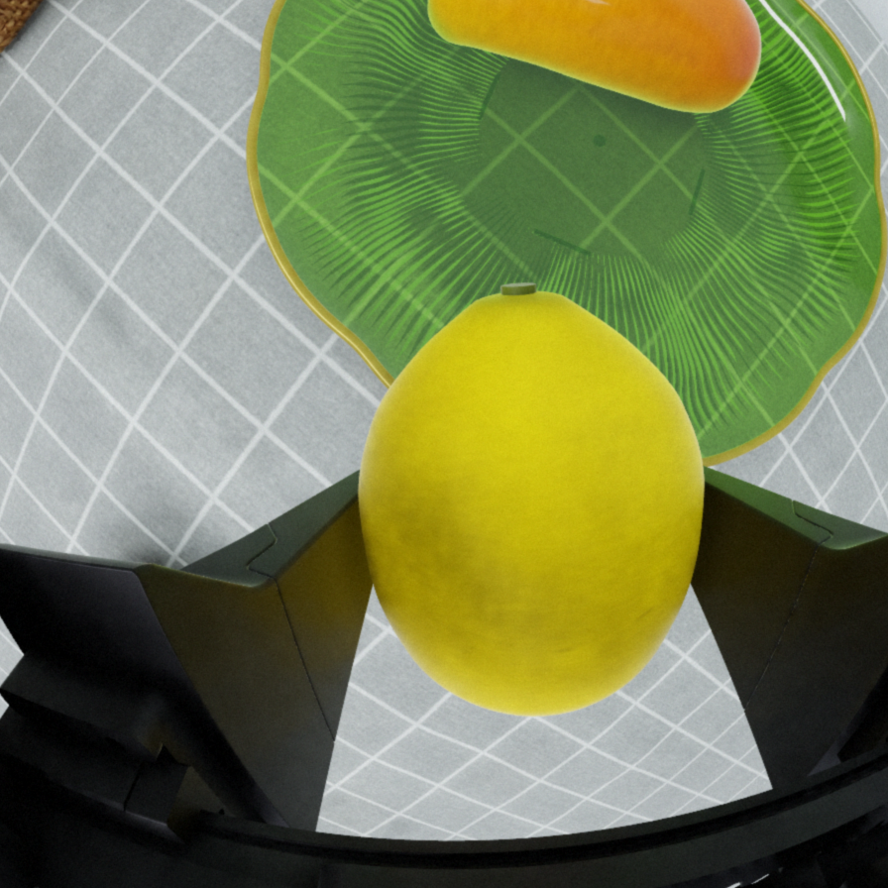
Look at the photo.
Input: What's the lateral misalignment of the orange mango relative to the jaws? Reply in plain English.
Output: Maybe 0.043 m to the right.
Input: How far does the hand need to go straight ahead to be even with the orange mango? Reply in plain English.
Output: Estimated 0.046 m.
Input: Give the up/down error between the gripper's forward axis and the orange mango, measured in the wrist camera view. Reply in plain English.
Output: Should be 0.125 m up.
